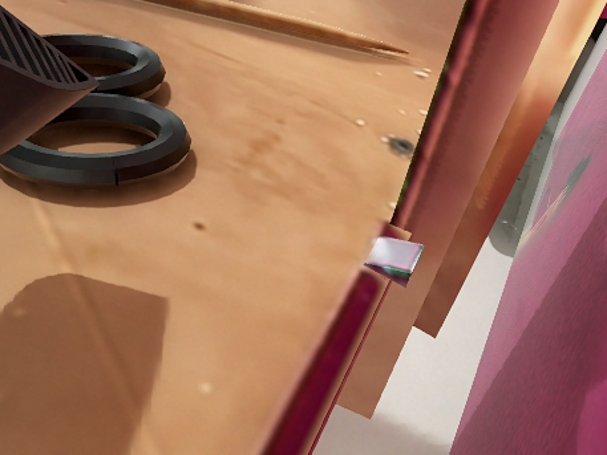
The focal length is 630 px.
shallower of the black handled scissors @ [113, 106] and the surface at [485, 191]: black handled scissors @ [113, 106]
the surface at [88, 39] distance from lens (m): 0.20
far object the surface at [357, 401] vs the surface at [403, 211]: surface at [357, 401]
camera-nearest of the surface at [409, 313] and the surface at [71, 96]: surface at [71, 96]
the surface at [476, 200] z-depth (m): 0.22
